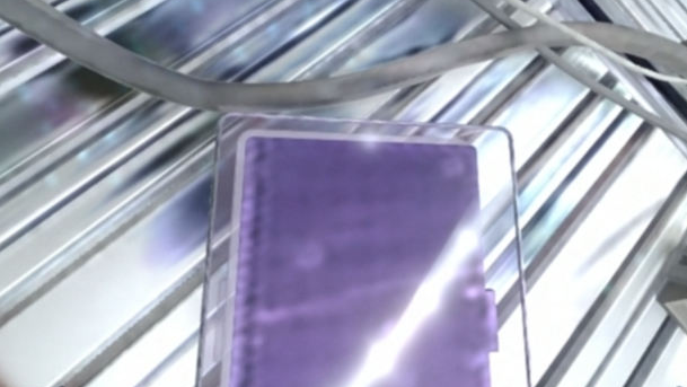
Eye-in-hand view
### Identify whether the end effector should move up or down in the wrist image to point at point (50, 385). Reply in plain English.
For pointing at point (50, 385), the required shift in the wrist image is down.

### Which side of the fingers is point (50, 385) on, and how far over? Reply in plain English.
The side offset from the fingertips to point (50, 385) works out to 121 millimetres to the left.

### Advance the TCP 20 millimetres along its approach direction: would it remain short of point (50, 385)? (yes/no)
Yes.

